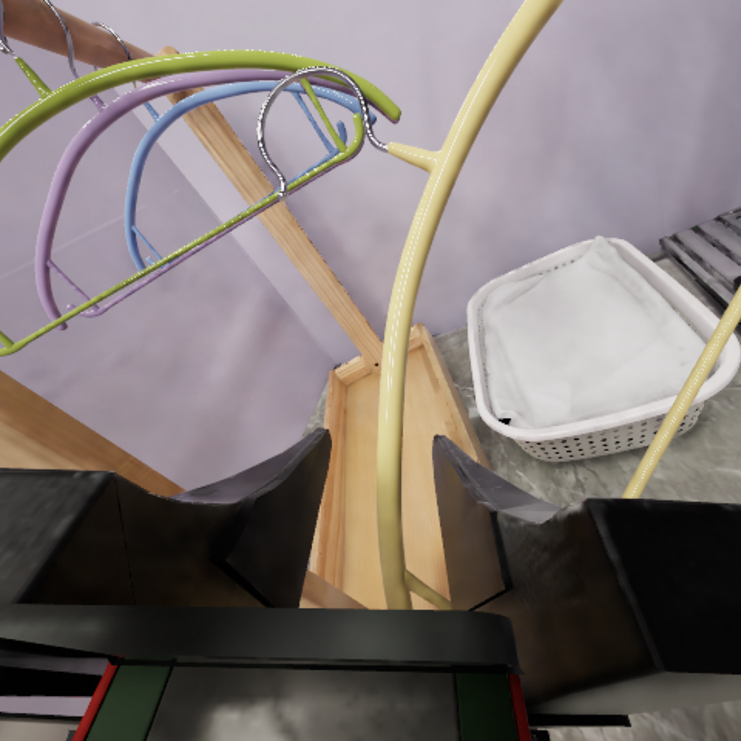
Of the green hanger at x=8, y=135 and the white basket at x=585, y=428, the fingertips are closer to the white basket.
The axial distance from the jaws to the blue hanger at x=216, y=91 is 33 centimetres.
The purple hanger at x=42, y=274 is at a depth of 35 centimetres.
Measured from the fingertips, the spot at x=690, y=360 is 33 centimetres away.
The side offset from the fingertips to the purple hanger at x=42, y=274 works out to 36 centimetres left.
The lateral correction needed for the blue hanger at x=216, y=91 is to the left.
